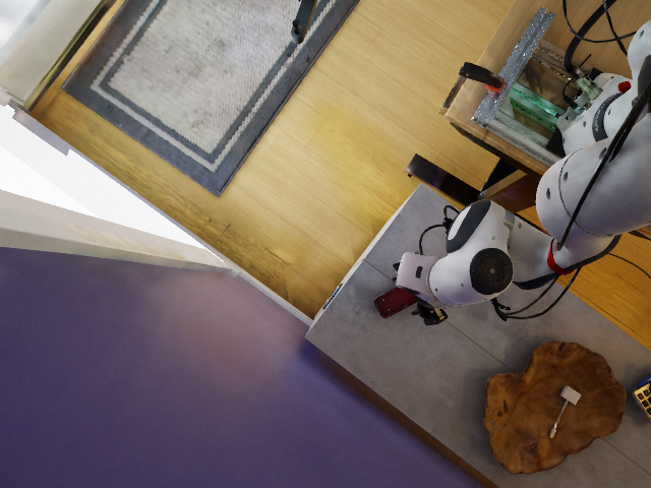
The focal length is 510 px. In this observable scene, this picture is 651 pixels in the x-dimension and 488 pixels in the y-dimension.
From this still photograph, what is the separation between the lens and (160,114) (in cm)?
196.7

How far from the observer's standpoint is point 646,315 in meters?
1.892

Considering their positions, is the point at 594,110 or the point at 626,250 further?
the point at 626,250

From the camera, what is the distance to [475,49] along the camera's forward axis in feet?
6.457

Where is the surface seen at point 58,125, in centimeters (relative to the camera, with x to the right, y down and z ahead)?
(-103.8, -46.1, 197.8)

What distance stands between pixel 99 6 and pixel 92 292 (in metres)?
1.802

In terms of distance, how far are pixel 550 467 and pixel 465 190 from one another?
991mm

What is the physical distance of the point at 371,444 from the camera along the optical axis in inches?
32.03

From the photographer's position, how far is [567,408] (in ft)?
3.659

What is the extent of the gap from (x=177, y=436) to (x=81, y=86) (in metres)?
1.935

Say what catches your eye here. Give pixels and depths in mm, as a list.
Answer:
- brown wooden slab [526, 395]: 1117 mm
- white adapter [568, 392]: 1107 mm

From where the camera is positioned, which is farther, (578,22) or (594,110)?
(578,22)

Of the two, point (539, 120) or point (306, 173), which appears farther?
point (306, 173)

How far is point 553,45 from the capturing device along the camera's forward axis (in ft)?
3.821

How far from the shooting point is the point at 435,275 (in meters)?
0.855

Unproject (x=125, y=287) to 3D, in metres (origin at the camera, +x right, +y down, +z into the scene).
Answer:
(-0.281, 0.061, 0.716)

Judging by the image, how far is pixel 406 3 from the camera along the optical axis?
1.987m

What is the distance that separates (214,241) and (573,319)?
1271 mm
